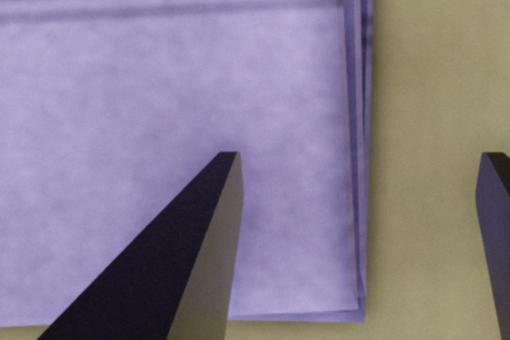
<question>Does reaching the spot at (x=3, y=178) mean moving the hand left or right?</question>
<answer>left</answer>
<question>Where does the spot at (x=284, y=32) sit, left or right, with respect to the gripper?</question>
<answer>left</answer>
<question>Suppose you drive the end effector forward by 6.2 cm. Would you still come up short of the spot at (x=284, y=32)? True or false?</question>
<answer>false</answer>
<question>Along the approach axis, how far is the spot at (x=3, y=178) ahead of the jaws (centimeters)?</question>
<answer>1.9 cm</answer>
